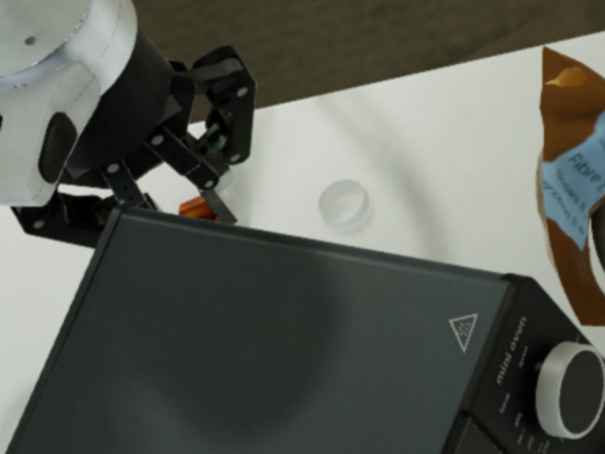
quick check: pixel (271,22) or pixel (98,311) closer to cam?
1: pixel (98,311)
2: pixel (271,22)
1: pixel (98,311)
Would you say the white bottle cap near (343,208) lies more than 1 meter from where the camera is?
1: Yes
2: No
1: Yes
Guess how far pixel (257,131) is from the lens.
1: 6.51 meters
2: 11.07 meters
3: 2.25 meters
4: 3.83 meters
3: 2.25 meters
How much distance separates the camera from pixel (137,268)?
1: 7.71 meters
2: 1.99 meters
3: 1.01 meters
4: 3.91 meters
2: 1.99 meters
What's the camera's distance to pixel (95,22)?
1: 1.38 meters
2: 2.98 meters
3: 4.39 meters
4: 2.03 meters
4: 2.03 meters
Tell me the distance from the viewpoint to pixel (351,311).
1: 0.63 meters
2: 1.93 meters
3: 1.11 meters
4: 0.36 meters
2: 1.93 meters
